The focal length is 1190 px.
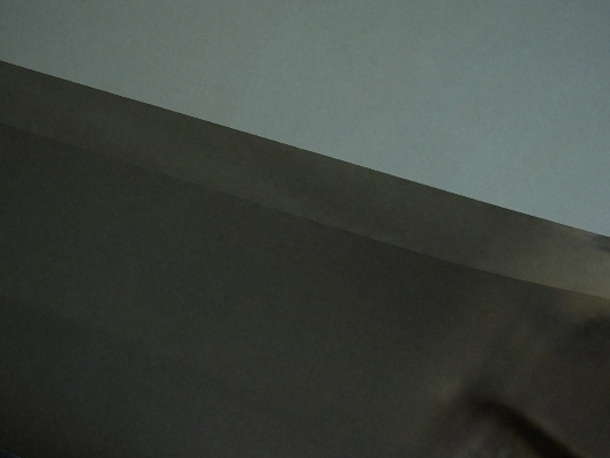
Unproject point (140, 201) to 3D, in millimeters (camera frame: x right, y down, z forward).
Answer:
(-64, -11, 466)

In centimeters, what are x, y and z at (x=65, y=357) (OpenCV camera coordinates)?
(-9.6, 5.1, 48.2)

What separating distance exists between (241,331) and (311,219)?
0.050 m

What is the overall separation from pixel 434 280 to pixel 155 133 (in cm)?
15.4

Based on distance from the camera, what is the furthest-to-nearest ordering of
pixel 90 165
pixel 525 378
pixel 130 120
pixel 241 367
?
1. pixel 130 120
2. pixel 90 165
3. pixel 241 367
4. pixel 525 378

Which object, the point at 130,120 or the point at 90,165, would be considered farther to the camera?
the point at 130,120

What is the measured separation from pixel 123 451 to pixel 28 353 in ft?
0.184

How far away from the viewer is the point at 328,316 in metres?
0.433

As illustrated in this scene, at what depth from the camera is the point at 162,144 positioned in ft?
1.631

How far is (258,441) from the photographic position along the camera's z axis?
1.478ft

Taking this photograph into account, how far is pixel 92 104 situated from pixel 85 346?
0.395 feet

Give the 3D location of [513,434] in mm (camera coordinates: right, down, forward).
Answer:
(72, 70, 406)

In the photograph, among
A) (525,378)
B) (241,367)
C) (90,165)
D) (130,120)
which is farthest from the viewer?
(130,120)

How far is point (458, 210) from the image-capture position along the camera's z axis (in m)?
0.474

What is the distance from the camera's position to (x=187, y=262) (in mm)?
456

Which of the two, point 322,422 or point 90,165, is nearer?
point 322,422

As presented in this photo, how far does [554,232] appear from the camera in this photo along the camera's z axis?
46.5cm

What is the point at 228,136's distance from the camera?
522 mm

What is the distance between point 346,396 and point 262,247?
0.064 meters

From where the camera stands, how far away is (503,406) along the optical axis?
0.408 meters

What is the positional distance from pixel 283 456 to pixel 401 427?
53 millimetres

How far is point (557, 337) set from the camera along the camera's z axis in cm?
40.4

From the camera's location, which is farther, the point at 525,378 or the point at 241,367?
the point at 241,367
